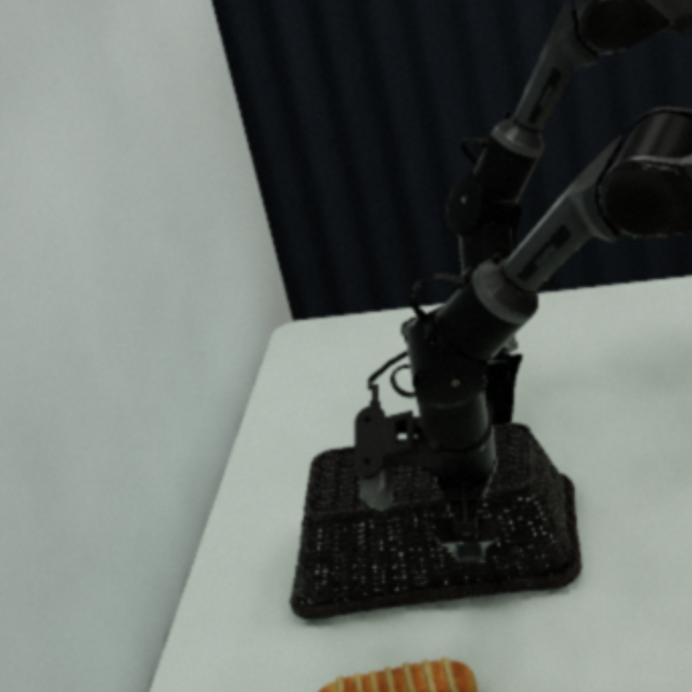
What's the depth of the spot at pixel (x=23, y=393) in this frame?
Its depth is about 1.40m.

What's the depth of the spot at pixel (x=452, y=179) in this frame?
Its depth is about 2.89m.

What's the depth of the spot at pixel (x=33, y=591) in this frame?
Its depth is about 1.36m.

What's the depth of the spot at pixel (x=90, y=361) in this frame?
Its depth is about 1.56m.

